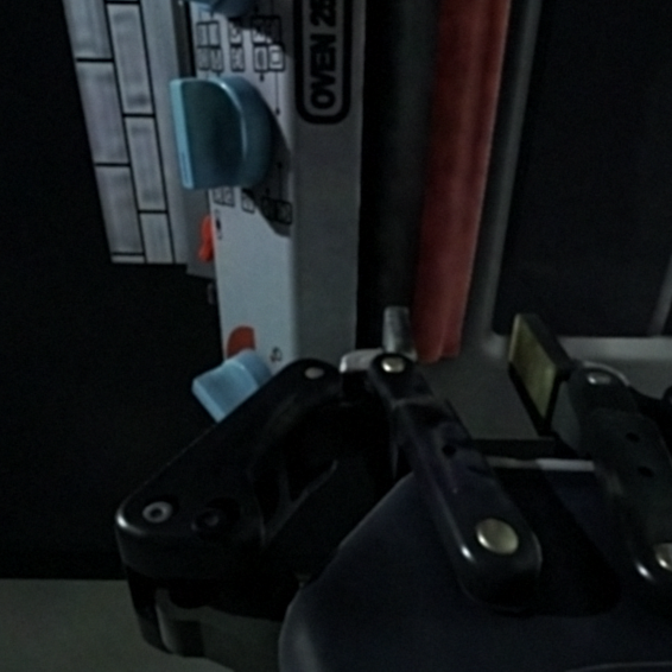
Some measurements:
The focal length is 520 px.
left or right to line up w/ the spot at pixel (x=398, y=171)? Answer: Left, that's it.
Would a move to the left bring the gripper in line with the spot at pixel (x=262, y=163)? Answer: yes
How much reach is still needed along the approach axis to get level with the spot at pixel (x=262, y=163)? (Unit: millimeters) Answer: 51 mm forward.
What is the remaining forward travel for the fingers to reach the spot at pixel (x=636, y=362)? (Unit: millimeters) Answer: Something like 81 mm.
